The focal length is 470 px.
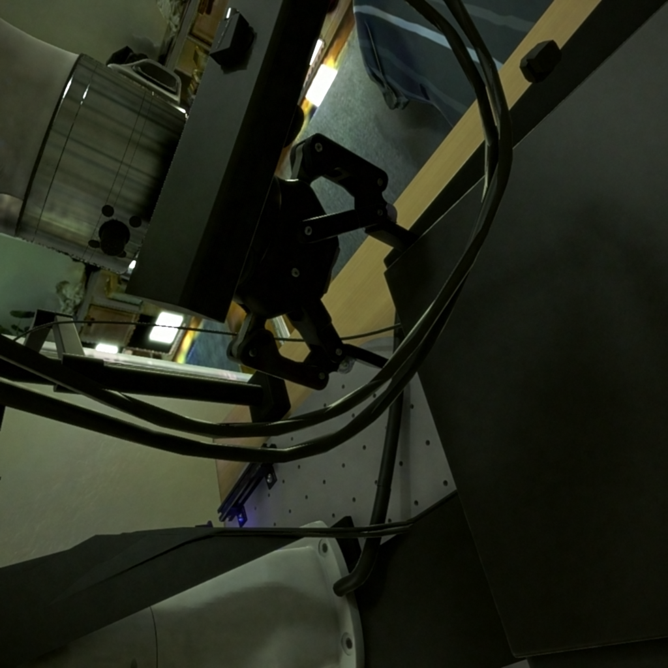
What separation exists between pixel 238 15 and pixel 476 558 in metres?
0.346

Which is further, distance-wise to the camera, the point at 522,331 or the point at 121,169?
the point at 522,331

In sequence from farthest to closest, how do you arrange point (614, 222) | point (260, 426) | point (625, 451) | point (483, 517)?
point (483, 517), point (614, 222), point (625, 451), point (260, 426)

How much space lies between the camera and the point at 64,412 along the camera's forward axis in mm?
111

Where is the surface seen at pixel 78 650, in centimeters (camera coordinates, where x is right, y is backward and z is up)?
(-19.9, -36.9, -24.6)

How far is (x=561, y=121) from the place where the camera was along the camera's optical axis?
0.240 meters

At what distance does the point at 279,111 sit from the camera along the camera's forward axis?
0.171 m

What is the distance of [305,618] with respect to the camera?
40.8 centimetres

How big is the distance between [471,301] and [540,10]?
1168 mm

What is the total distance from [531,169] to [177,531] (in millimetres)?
382

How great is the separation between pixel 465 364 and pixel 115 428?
190 millimetres

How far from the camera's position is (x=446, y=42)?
136.7 cm

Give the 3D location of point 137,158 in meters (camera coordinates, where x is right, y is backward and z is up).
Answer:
(-0.081, -0.196, 0.073)

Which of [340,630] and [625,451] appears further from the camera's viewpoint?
[340,630]

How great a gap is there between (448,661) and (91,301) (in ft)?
6.327

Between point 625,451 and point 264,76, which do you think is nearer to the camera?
point 264,76

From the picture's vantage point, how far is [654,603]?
0.569 ft

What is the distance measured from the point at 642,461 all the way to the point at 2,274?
82.45 inches

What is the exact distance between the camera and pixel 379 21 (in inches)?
66.88

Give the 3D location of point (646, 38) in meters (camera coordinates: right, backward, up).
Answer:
(0.141, -0.214, 0.133)

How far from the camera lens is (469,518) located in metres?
0.241

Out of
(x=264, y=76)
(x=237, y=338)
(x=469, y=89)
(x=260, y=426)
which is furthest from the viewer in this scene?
(x=469, y=89)

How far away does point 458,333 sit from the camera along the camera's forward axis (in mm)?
268
